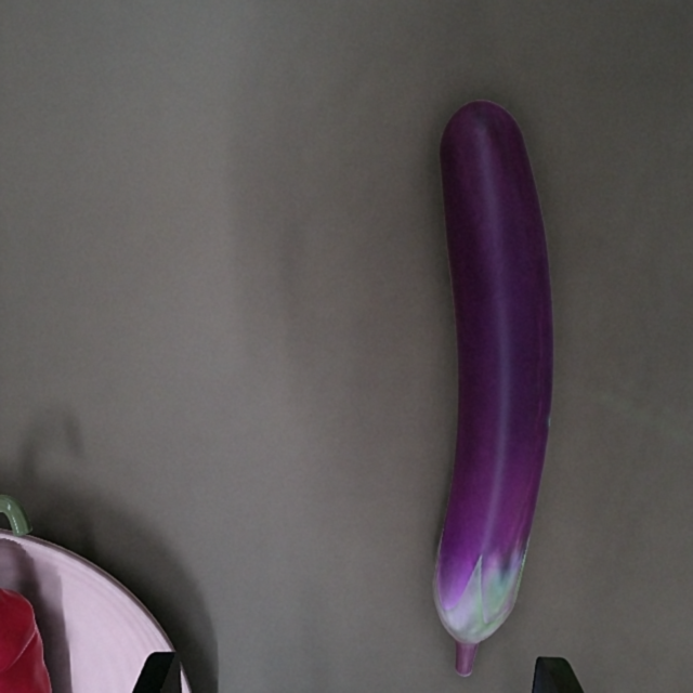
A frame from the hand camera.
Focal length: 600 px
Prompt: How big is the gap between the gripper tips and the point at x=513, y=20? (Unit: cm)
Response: 24.1

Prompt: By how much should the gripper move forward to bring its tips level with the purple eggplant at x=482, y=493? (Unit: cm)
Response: 9.1

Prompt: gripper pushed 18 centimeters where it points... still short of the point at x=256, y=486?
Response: Nope.

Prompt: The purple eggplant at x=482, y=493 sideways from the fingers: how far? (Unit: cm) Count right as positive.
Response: 5.4

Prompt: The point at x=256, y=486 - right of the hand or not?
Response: Nope.

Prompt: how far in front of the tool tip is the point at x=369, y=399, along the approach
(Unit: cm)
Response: 12.6

